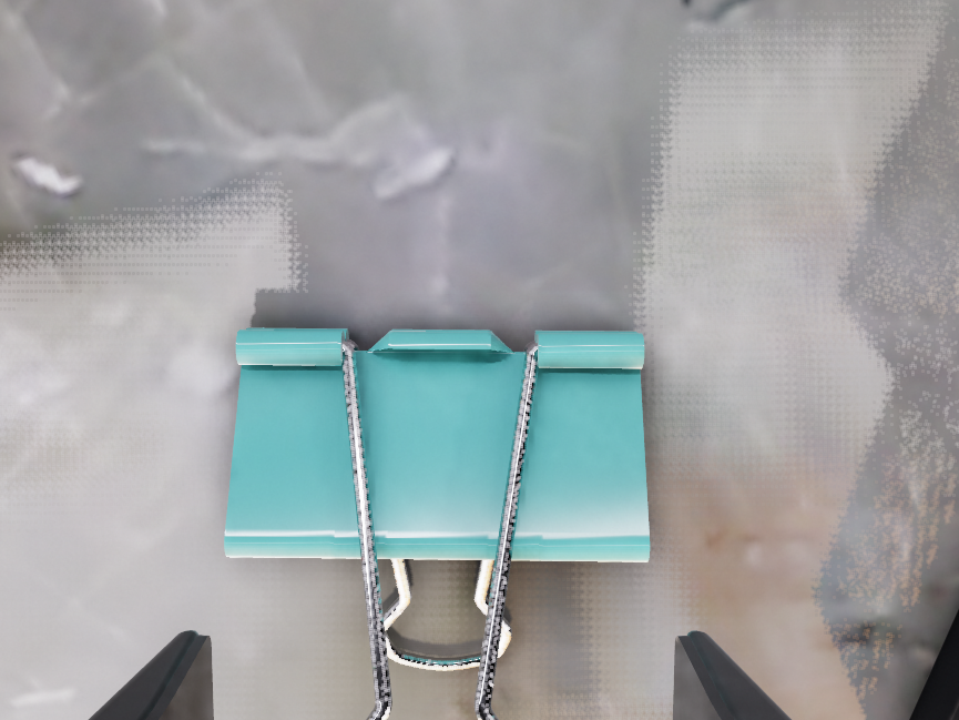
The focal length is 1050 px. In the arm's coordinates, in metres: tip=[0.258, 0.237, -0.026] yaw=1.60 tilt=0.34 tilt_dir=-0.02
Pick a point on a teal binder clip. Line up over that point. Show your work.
Teal binder clip: pixel (451, 442)
Where the gripper would land: (449, 528)
Gap right in the picture ≈ 0.000 m
Gap up in the picture ≈ 0.007 m
Picture right, in the arm's axes = (cos(yaw), sin(yaw)) = (cos(1.60), sin(1.60)) = (-0.029, 1.000)
Picture up, in the arm's axes = (-sin(yaw), cos(yaw)) = (-1.000, -0.029)
Move = gap right · picture right + gap up · picture up = 0.000 · (-0.029, 1.000) + 0.007 · (-1.000, -0.029) = (-0.007, 0.000) m
New position = tip + move = (0.258, 0.237) + (-0.007, 0.000) = (0.251, 0.237) m
Length of the move = √((-0.007)² + 0.000²) = 0.007 m
Lined up before moving (within 0.02 m)? 0.007 < 0.02, so yes
